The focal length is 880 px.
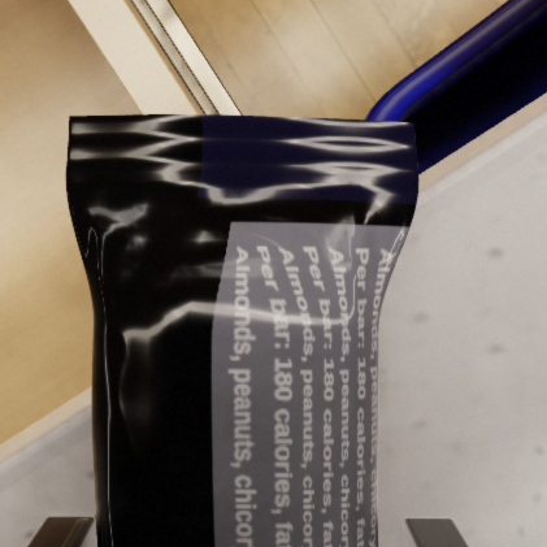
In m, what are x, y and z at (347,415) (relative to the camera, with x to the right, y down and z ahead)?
(0.009, 0.018, 0.110)

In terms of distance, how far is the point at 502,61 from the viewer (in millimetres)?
1001

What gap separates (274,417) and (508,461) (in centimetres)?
7.8

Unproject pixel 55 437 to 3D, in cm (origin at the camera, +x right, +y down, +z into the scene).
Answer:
(-4.2, 3.2, 17.0)

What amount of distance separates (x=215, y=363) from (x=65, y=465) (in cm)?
7.5

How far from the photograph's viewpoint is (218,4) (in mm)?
997

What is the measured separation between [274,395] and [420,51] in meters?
0.948

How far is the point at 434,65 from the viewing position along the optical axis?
0.511 meters

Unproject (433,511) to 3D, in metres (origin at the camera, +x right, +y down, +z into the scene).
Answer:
(0.031, 0.046, 0.172)

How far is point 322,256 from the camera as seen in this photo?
112 mm

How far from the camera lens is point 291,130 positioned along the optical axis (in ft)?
0.375

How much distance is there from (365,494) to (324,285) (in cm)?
2.7

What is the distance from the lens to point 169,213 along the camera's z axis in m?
0.111

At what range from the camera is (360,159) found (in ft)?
0.374

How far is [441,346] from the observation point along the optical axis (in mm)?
169

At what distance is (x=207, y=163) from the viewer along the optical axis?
0.370ft

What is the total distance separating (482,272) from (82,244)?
0.276 ft
